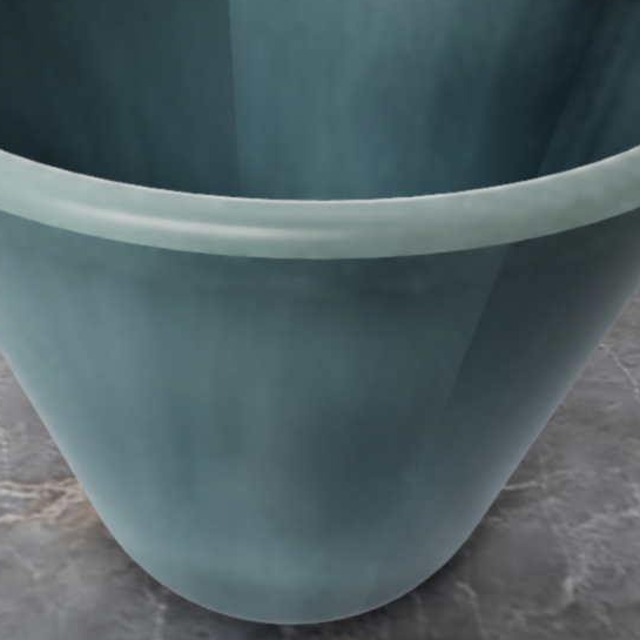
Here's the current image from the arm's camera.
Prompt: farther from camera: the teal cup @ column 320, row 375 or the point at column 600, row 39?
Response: the point at column 600, row 39

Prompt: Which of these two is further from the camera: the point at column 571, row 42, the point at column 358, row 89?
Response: the point at column 358, row 89

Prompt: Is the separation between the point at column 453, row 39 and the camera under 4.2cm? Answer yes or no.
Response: no

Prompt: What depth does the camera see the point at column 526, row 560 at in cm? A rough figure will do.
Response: around 9cm

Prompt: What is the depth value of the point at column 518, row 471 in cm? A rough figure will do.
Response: around 10cm

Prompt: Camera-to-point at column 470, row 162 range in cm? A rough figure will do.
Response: around 9cm

